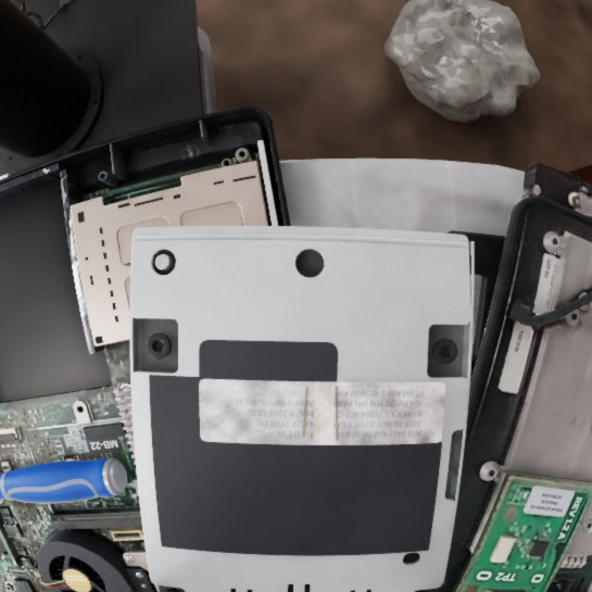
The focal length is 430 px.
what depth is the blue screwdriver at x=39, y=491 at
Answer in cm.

16.7

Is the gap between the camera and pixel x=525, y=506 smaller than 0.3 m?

yes

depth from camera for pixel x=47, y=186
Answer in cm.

18.3

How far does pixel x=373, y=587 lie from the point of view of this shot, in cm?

8.4

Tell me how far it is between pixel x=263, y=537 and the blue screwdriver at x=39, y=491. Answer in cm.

14.9

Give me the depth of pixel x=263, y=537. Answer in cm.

8.4

